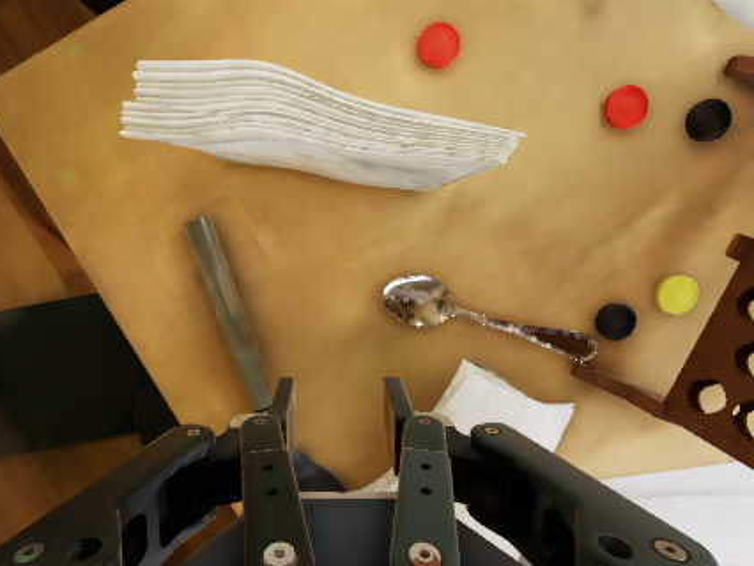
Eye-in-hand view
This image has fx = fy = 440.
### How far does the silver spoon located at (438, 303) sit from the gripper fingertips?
204 millimetres.

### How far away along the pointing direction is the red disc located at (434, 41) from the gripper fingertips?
185 millimetres.

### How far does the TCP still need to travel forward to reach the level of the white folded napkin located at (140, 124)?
25 millimetres.

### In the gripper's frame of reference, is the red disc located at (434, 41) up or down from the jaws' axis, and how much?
200 millimetres up.

